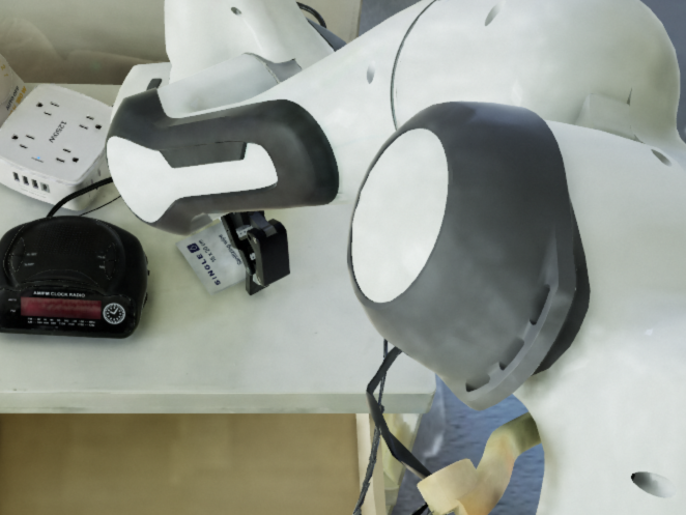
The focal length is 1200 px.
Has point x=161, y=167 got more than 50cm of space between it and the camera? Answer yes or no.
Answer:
Yes
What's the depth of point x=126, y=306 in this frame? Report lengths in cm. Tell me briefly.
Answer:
The camera is 102.7cm from point x=126, y=306.
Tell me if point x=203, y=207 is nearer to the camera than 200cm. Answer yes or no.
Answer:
Yes
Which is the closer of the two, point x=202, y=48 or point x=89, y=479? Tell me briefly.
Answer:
Point x=202, y=48, I think.
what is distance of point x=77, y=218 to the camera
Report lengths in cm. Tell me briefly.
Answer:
Roughly 106.6cm.
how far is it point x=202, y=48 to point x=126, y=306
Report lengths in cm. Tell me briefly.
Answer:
That's roughly 27.9cm.
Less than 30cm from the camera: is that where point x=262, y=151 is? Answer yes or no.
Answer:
No
